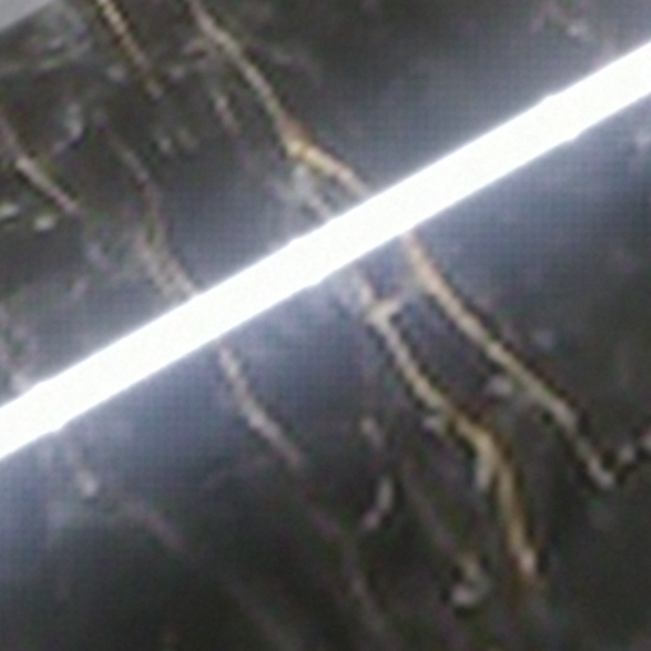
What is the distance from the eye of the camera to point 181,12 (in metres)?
0.325

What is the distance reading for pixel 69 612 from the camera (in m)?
0.275

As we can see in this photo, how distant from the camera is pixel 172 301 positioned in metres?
0.296

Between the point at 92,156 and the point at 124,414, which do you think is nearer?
the point at 124,414

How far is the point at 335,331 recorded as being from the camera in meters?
0.285

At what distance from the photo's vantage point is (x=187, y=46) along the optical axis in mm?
321

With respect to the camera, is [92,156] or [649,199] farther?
[92,156]

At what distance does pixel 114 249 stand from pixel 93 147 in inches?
1.12

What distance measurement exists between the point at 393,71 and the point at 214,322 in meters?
0.072

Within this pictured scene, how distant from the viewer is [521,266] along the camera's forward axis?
281mm

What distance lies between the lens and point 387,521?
267 mm

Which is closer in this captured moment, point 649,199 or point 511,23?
point 649,199

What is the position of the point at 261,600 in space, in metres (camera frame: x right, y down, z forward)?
(-0.013, 0.054, 0.267)

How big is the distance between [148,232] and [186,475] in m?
0.059

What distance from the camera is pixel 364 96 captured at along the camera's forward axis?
0.305 meters

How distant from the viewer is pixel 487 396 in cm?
27.2

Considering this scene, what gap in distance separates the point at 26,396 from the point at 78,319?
2.1cm

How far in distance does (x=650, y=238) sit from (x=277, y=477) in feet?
0.303

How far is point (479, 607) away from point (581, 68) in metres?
0.121

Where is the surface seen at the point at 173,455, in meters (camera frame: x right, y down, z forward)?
(-0.032, 0.027, 0.282)

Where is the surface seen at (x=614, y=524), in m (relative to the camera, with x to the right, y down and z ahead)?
(0.056, 0.038, 0.257)
